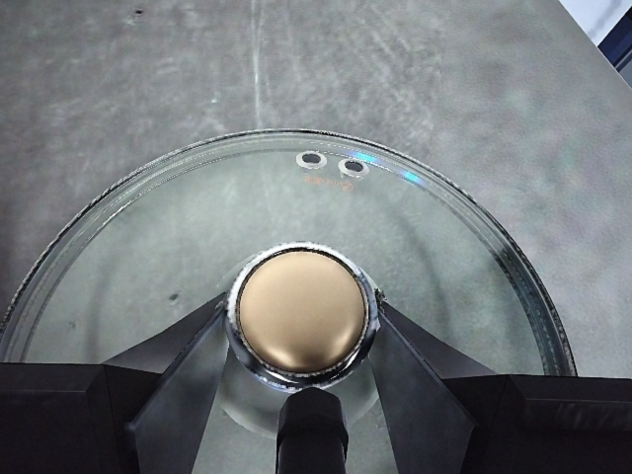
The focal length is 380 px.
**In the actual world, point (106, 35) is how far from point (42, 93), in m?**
The estimated distance from point (42, 93) to point (106, 35) is 0.068 metres.

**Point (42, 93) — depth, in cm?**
The estimated depth of point (42, 93) from the camera is 26.3 centimetres.

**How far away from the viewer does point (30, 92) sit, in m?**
From the viewpoint of this photo, point (30, 92) is 0.262 metres away.

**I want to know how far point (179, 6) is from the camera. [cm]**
In this image, the depth of point (179, 6) is roughly 31.0 centimetres.

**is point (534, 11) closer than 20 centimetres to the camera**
nope

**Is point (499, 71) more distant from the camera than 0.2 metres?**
yep

